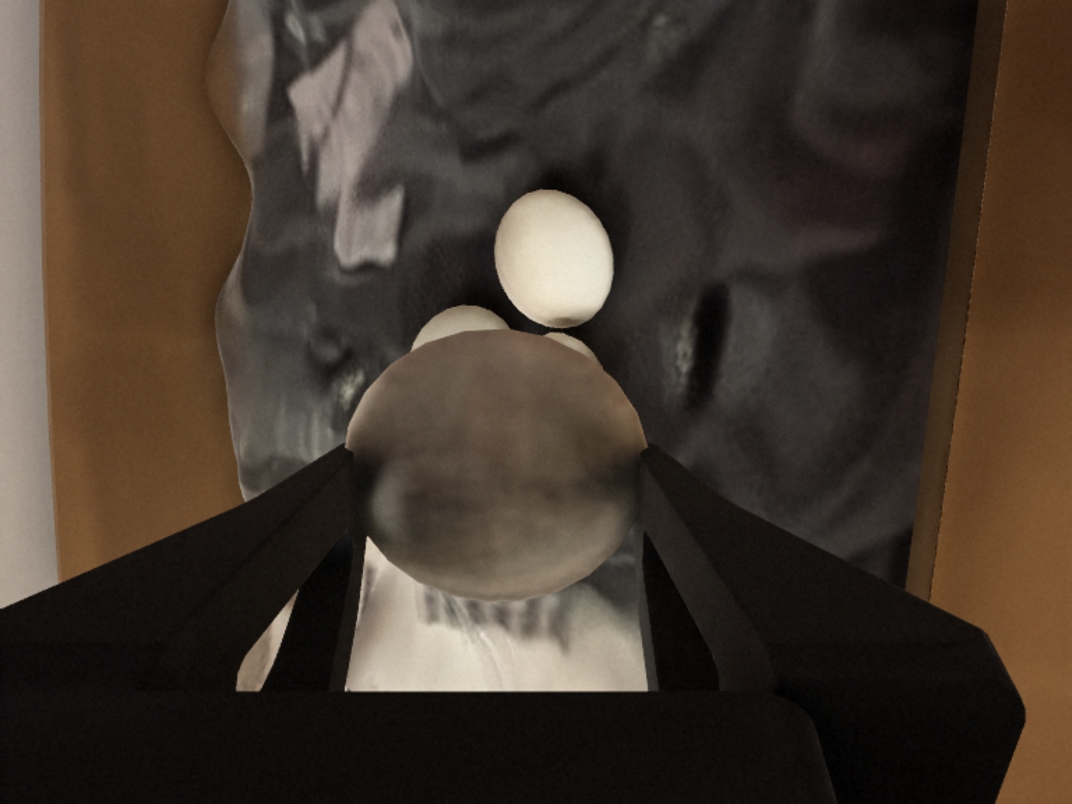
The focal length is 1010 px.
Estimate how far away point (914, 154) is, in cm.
24.9
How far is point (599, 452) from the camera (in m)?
0.142
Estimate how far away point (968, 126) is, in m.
0.193
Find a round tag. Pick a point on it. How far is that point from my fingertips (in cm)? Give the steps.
Where the fingertips would meet: at (500, 476), depth ≈ 15.7 cm
Round tag: at (443, 455), depth ≈ 14.0 cm
Ahead = object depth - fingertip depth = 14.0 - 15.7 = -1.7 cm
Right of the fingertips ≈ -0.7 cm
Down from the fingertips ≈ -0.4 cm
Total distance = √(ahead² + right² + down²) = √((-1.7)² + (-0.7)² + (-0.4)²) = 1.9 cm
